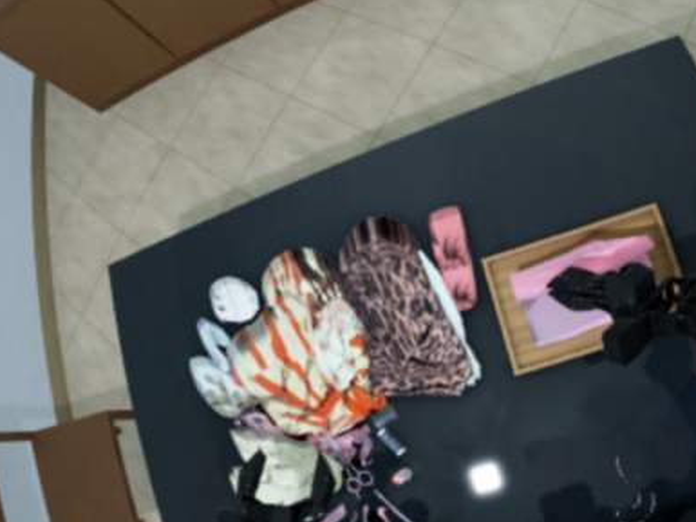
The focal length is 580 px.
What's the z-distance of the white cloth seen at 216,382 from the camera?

About 1178 mm.

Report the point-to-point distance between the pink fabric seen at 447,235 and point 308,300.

Somewhere around 302 mm.

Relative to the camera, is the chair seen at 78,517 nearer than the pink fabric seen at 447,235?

nope

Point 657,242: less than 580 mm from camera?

nope

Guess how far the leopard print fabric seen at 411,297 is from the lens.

About 1047 mm.

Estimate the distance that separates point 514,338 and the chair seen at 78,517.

Close to 1471 mm.

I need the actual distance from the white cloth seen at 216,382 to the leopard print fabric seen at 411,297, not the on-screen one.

Close to 454 mm.

